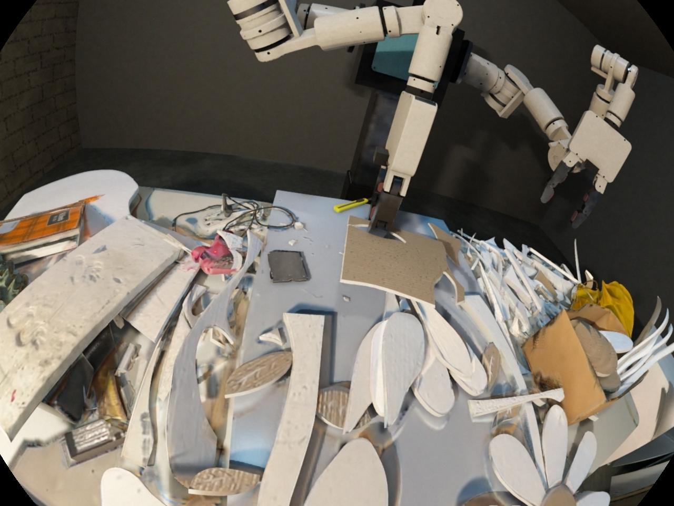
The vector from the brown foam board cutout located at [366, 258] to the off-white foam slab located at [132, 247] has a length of 421 mm.
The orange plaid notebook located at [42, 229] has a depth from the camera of 298 mm.
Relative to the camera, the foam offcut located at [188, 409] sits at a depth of 252 mm.
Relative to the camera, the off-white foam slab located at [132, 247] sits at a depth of 394 mm.
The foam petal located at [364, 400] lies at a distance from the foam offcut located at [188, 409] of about 219 mm.
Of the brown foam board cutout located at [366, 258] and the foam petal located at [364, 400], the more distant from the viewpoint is the brown foam board cutout.
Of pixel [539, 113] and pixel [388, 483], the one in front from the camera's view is pixel [388, 483].
